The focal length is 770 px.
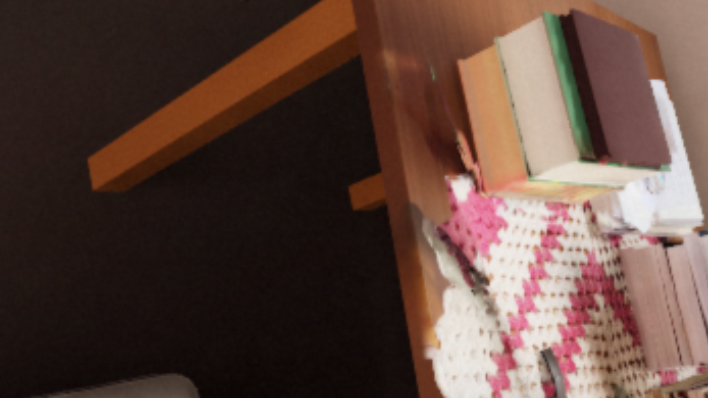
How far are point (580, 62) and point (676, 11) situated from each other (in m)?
0.797

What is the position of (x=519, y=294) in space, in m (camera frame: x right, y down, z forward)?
(0.187, 0.108, 0.847)

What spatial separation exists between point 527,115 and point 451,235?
0.152 meters

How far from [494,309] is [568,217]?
0.760 feet

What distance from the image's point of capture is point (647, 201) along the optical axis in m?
1.054

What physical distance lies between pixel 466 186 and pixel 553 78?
14.8 centimetres

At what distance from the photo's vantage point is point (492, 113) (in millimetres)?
856

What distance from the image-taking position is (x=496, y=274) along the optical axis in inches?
32.61

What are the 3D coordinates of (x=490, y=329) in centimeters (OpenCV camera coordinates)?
(14.5, 13.7, 79.2)

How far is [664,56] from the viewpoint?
4.829ft

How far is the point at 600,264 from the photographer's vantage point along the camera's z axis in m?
0.999

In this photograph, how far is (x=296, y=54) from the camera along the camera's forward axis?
39.90 inches

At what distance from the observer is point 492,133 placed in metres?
0.854

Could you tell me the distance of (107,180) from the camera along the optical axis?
1.355 metres
